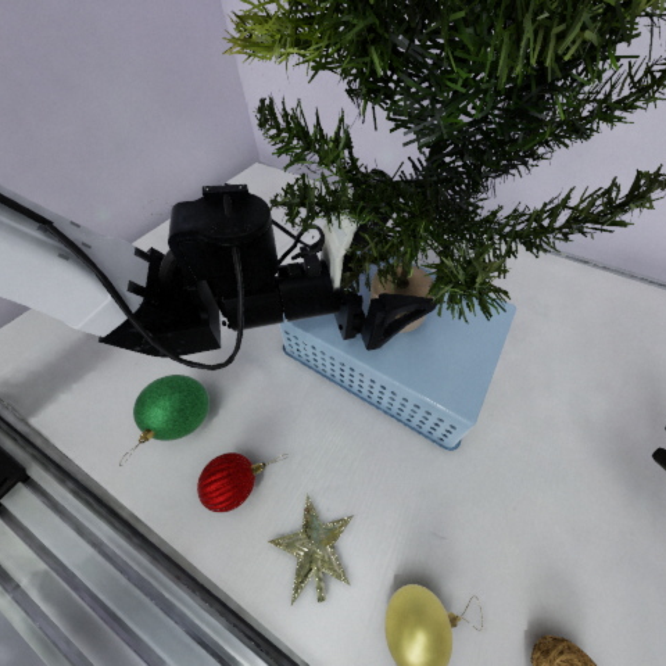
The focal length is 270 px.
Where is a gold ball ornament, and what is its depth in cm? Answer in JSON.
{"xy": [414, 627], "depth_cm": 22.4}
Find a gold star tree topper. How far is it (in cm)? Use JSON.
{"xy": [317, 550], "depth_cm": 28.9}
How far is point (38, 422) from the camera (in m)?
0.366
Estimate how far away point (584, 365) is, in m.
0.421
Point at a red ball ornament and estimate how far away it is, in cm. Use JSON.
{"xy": [215, 479], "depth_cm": 28.2}
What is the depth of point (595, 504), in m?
0.321
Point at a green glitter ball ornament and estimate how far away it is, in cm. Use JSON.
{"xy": [157, 404], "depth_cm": 30.4}
